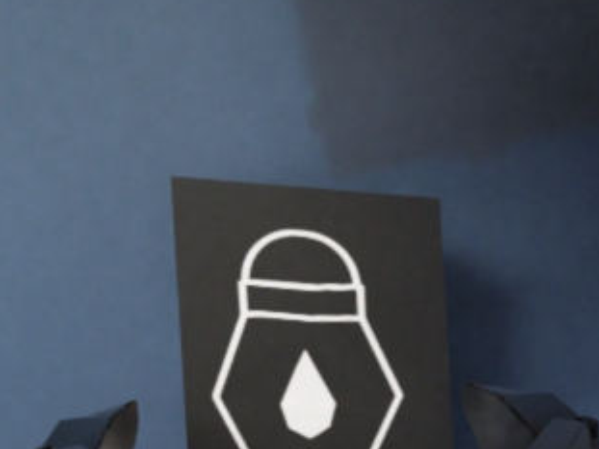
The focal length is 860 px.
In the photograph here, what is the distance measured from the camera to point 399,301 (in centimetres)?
23.6

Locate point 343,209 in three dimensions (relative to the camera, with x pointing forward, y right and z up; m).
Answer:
(0.238, 0.012, 0.004)

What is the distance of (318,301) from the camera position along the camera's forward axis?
0.236 m

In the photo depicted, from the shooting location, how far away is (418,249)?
0.775 ft

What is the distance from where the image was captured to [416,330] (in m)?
0.235

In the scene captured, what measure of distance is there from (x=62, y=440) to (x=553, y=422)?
0.099 meters

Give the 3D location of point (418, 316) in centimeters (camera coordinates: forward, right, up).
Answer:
(23.5, 3.2, -2.5)

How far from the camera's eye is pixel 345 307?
0.236m

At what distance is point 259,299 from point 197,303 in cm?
1.7

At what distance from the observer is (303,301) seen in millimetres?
236

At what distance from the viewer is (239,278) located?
0.237m

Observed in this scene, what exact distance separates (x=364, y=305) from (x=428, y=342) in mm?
20

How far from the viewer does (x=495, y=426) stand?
0.649 ft

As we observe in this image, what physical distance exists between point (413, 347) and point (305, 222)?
4.5 cm

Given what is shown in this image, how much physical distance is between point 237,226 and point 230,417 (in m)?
0.053

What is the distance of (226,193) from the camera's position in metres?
0.239

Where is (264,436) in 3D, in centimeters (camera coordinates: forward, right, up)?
(23.3, -0.9, -5.8)

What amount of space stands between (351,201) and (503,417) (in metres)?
0.074
